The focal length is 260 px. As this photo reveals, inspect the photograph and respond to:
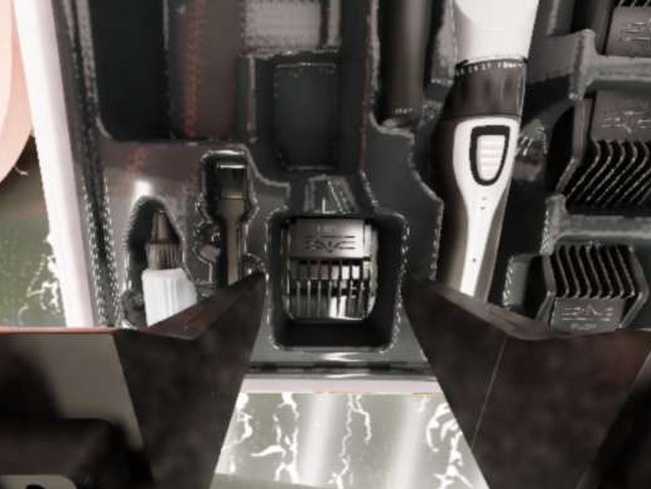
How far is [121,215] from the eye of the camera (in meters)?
0.101

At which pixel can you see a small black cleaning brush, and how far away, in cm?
(234,206), 11.1 cm

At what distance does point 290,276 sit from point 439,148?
0.089 metres

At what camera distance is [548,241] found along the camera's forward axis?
0.116m

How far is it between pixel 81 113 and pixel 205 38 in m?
0.070

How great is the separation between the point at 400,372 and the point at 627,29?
0.165m

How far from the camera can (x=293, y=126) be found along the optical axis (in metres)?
0.134

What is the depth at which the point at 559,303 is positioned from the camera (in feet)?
0.424

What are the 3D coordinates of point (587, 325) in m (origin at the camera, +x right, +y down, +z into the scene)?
(0.124, 0.038, 0.133)

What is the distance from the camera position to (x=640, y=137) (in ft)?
0.382

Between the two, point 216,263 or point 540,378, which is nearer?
point 540,378

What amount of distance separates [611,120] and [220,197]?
0.167m

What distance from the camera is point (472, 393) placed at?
0.234ft

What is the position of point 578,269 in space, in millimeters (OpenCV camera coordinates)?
(117, 11, 129)

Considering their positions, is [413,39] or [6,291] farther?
[6,291]

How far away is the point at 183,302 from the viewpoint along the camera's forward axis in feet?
0.358

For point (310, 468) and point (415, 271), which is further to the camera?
point (310, 468)

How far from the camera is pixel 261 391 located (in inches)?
4.45
